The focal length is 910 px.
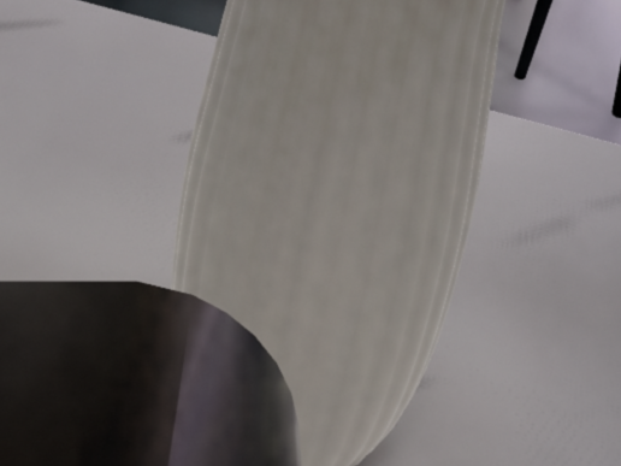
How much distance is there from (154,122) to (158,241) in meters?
0.090

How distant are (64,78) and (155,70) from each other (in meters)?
0.051

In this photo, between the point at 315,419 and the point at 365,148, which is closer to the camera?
the point at 365,148

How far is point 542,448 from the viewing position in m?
0.358

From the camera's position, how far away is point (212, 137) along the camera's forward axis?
24.6 centimetres

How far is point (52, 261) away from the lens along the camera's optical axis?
0.393 m

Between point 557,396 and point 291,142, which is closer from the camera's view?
point 291,142

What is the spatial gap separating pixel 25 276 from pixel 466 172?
217 mm

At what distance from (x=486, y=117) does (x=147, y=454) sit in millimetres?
236

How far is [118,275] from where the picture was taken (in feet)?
1.289

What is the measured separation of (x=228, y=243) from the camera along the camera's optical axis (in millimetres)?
255

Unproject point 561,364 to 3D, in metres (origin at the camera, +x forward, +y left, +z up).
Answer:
(0.391, -0.106, -0.056)

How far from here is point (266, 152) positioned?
0.761ft

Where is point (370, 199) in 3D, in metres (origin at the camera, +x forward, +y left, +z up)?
(0.234, -0.015, 0.009)

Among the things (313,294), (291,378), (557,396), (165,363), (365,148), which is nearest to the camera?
(165,363)

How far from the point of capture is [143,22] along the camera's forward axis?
544mm

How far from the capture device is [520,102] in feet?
6.099

